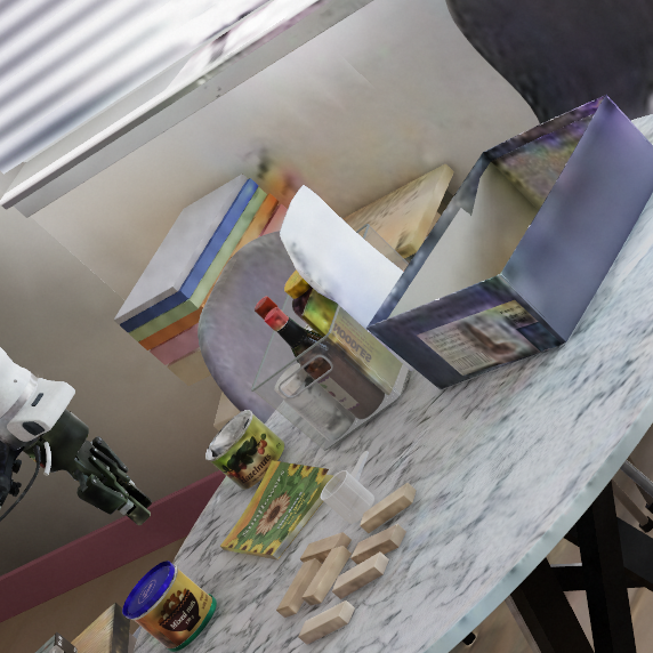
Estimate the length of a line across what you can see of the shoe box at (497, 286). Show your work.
Actual span ≈ 40.3 cm
Edge pixels: (433, 384), (617, 107)
Span in pixels = √((617 − 433)² + (384 − 107)²) = 333 px
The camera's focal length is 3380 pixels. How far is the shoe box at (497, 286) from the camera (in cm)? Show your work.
Depth = focal length × actual span / span in pixels = 3380 × 40.3 / 333 = 409.1 cm
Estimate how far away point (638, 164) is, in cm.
402.7
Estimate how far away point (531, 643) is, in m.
4.932
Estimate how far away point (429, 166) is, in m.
5.821
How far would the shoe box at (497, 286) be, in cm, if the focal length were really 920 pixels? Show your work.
Depth = focal length × actual span / span in pixels = 920 × 40.3 / 333 = 111.3 cm
